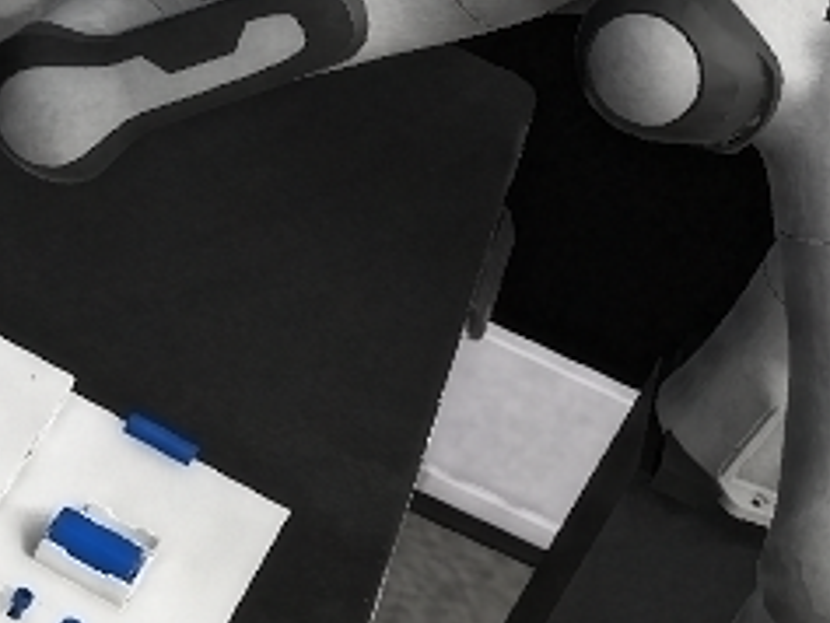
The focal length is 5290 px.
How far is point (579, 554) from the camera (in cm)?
378.0
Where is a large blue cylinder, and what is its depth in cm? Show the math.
Pixel: (96, 544)
Edge pixels: (56, 524), (139, 569)
Size in pixels = √((139 - 56)² + (569 - 524)²) = 94 px
Real size ≈ 6.0 cm
Depth = focal length · real size / size in pixels = 5290 · 6.0 / 94 = 337.7 cm
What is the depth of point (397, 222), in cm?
382.3
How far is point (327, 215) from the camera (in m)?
3.80
